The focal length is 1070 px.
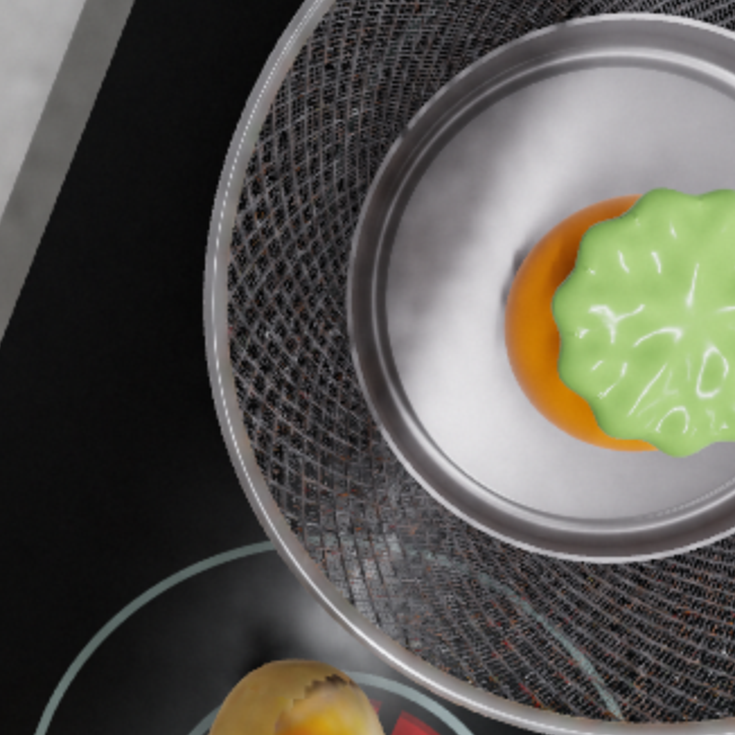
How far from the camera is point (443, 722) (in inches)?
7.58

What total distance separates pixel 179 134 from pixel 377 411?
6.0 centimetres

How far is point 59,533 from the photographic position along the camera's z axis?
0.632 feet

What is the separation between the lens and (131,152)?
19.1 centimetres

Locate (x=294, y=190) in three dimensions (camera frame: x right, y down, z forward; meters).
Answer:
(-0.010, -0.025, 0.154)

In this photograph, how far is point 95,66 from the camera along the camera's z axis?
0.626 ft

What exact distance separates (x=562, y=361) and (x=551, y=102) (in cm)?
6.4

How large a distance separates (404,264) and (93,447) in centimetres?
6.5

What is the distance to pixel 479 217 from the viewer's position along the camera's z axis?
0.617ft

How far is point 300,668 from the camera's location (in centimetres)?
17.1

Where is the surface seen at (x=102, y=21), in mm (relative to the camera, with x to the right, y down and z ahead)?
(-46, -59, 191)

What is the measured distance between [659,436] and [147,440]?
0.307ft

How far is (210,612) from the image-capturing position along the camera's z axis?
0.193 metres

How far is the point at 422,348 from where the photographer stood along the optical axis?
0.189 m

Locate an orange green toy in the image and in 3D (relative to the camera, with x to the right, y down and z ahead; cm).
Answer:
(641, 314), at (3.5, -0.6, 13.7)

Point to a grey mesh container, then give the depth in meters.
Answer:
[645,71], 0.187 meters
